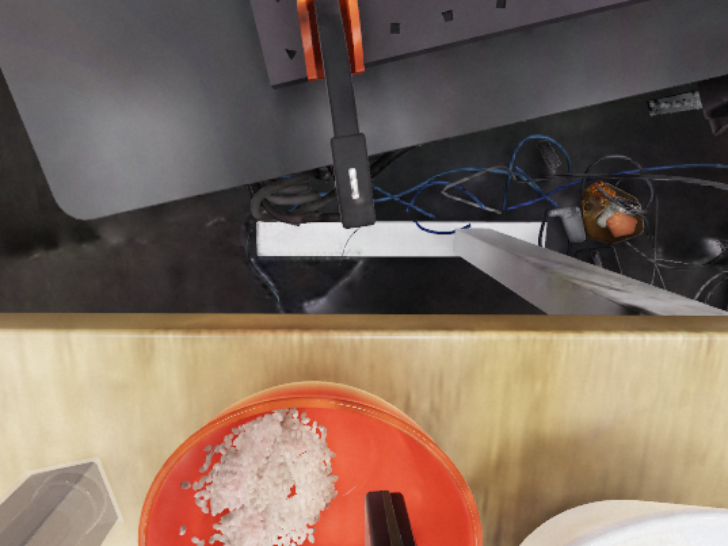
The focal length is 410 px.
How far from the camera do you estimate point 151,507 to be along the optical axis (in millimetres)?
126

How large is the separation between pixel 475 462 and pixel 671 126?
3.467 feet

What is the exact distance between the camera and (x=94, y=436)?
7.02 inches

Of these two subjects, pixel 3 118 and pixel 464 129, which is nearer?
pixel 464 129

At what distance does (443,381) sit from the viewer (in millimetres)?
182

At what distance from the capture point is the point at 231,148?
212 millimetres

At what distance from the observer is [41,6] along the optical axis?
18.7 cm

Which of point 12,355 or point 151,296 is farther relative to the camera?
point 151,296

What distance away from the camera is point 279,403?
0.394 ft

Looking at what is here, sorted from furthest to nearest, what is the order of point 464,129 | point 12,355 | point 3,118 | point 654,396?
point 3,118
point 464,129
point 654,396
point 12,355

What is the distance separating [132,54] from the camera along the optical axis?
7.73 inches

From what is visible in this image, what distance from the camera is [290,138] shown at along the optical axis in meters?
0.214

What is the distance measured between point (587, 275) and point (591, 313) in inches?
3.17

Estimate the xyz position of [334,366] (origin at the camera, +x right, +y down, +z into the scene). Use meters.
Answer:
(-0.013, 0.040, 0.177)

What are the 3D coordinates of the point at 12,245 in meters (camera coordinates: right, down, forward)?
(-0.818, -0.063, 0.912)

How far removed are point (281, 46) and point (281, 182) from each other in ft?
0.369

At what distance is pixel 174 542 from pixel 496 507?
0.139 metres
